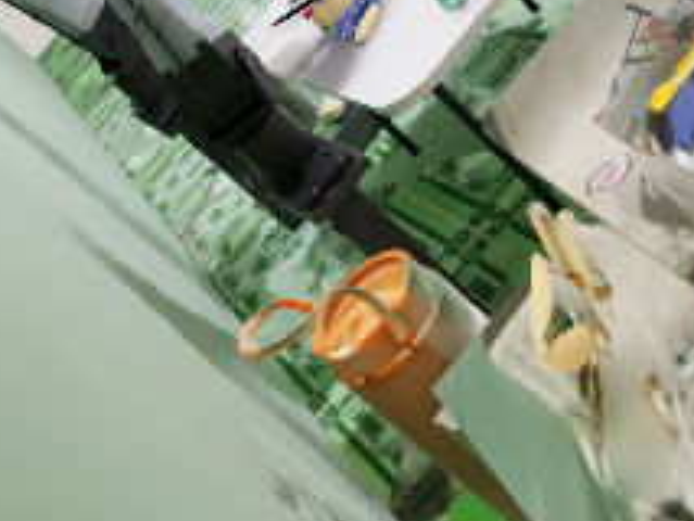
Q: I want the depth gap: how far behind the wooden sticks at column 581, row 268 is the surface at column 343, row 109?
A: About 1.20 m.
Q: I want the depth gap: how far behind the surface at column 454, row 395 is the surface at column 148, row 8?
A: About 0.31 m.
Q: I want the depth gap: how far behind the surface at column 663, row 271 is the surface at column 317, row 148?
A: About 0.44 m.
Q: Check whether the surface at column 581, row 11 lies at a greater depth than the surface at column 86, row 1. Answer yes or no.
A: No.
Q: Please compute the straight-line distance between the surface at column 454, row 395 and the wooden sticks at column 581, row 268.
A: About 0.15 m.
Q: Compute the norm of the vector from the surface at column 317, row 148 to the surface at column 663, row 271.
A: About 0.51 m.
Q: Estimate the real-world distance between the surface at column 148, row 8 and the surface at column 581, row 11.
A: About 0.40 m.
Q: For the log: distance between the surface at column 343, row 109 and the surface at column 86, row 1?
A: About 0.47 m.
